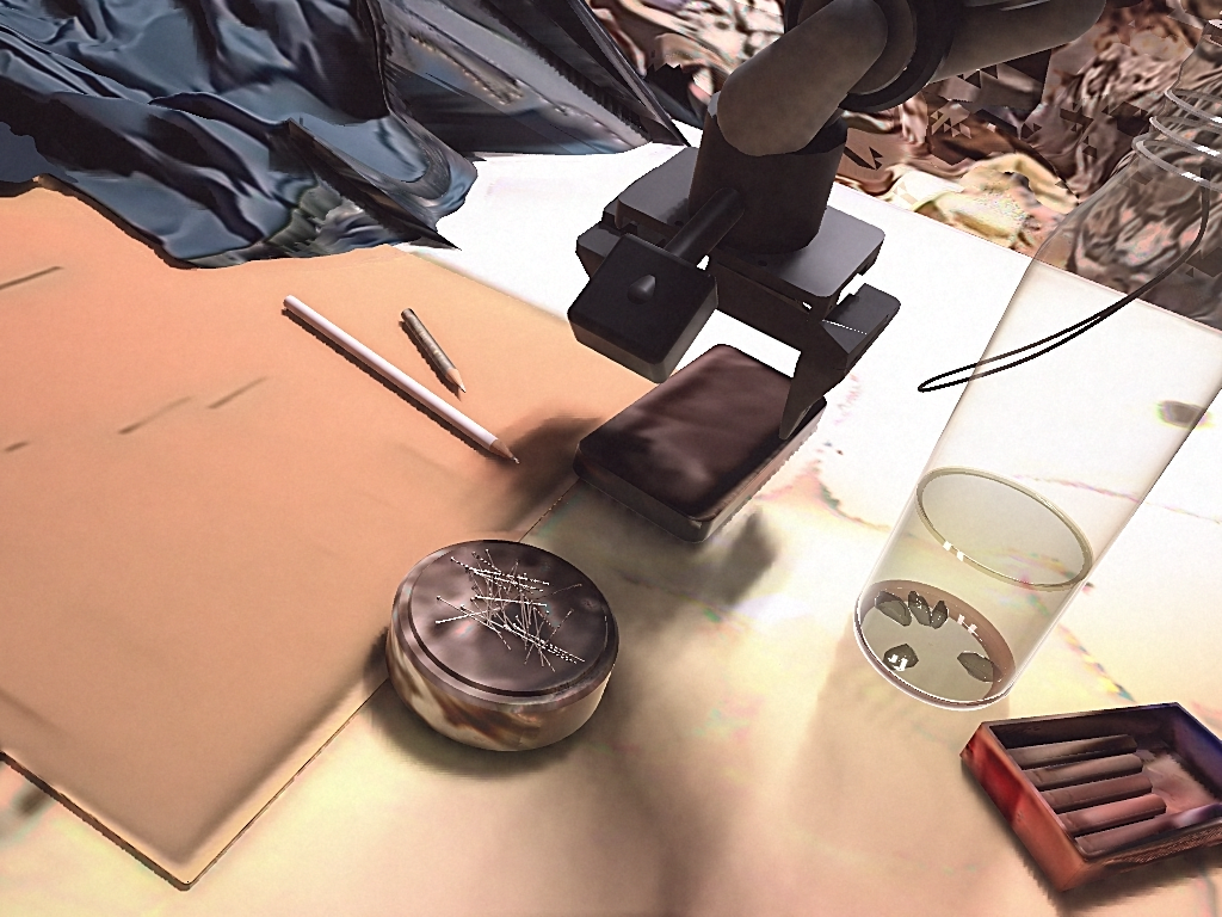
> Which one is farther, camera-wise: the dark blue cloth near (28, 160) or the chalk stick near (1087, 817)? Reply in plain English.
Probably the dark blue cloth.
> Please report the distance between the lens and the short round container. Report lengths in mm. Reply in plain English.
Somewhere near 338 millimeters.
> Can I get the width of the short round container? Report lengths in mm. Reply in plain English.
roughly 80 millimeters
